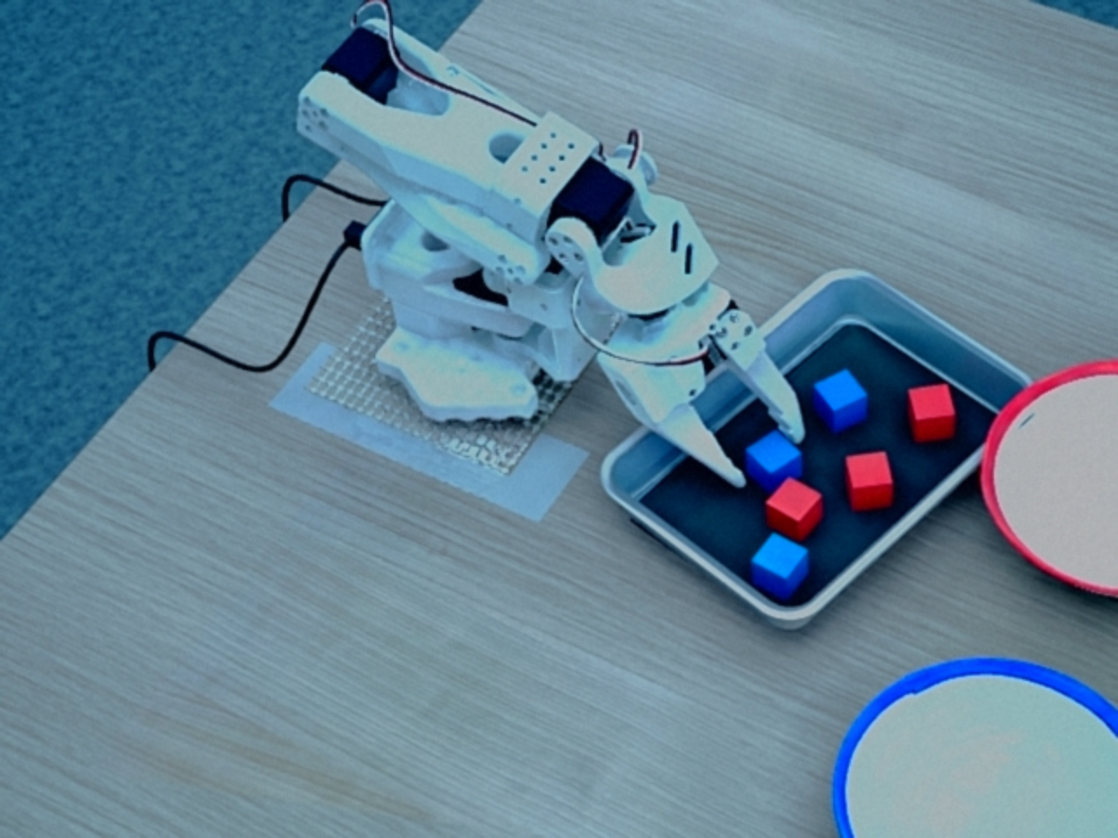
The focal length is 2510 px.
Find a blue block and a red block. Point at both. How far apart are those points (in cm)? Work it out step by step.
Blue block: pixel (776, 563), depth ~ 119.5 cm
Red block: pixel (870, 475), depth ~ 122.2 cm
Difference across the image ~ 6.3 cm
Depth difference = 122.2 - 119.5 = 2.7 cm
Total distance = sqrt(difference across the image**2 + depth difference**2) = sqrt(6.3**2 + 2.7**2) = 6.9 cm
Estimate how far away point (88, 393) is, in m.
2.314
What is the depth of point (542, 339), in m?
1.261
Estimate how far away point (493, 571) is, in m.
1.234
